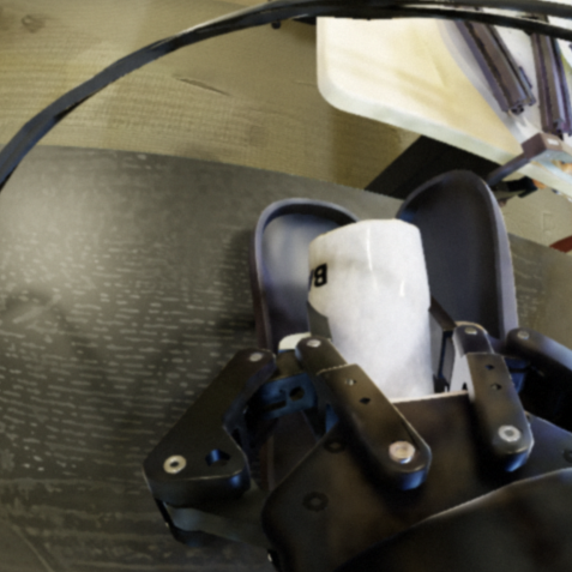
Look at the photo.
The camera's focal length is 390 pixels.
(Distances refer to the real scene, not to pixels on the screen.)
**Question:** Can you estimate how far the spot at (519, 392) is from the spot at (85, 121)?
**Answer:** I get 1173 mm.

**Question:** Depth check: which is nearer the camera, the spot at (85, 121) or the spot at (355, 349)?
**Answer:** Going with the spot at (355, 349).

**Question:** So how far away from us is the spot at (519, 392) in this picture?
**Answer:** That's 121 mm.

**Question:** Find the depth of the spot at (535, 46).
**Answer:** About 334 mm from the camera.

**Question:** Between the spot at (355, 349) and the spot at (535, 46), what's the distance?
**Answer:** About 453 mm.

**Question:** Please tell me the depth of the spot at (188, 396) as seen from the camera.
**Answer:** I'd say 193 mm.

**Question:** Checking: how far is the spot at (405, 89) from my camera right now?
**Answer:** Roughly 258 mm from the viewpoint.

**Question:** depth from camera for the spot at (169, 106)
**Answer:** It's about 1031 mm away.

